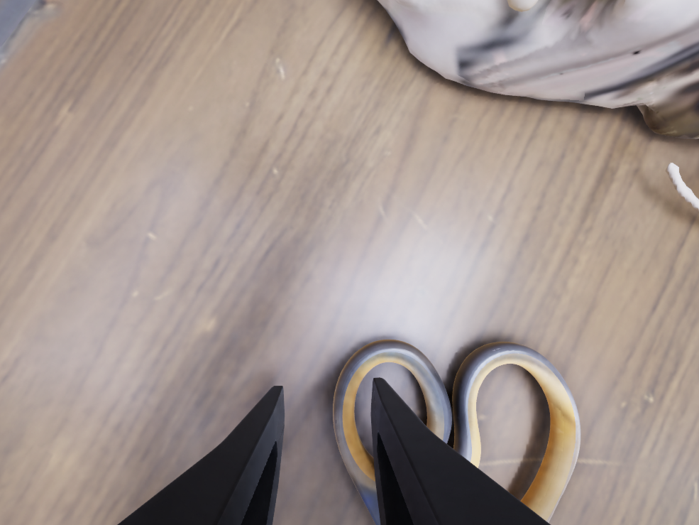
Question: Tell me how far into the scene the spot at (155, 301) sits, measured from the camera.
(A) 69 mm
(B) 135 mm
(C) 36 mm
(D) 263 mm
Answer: B

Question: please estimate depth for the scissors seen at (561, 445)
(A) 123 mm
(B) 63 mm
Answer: A

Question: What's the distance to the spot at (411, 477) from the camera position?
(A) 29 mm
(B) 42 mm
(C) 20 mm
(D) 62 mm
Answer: D

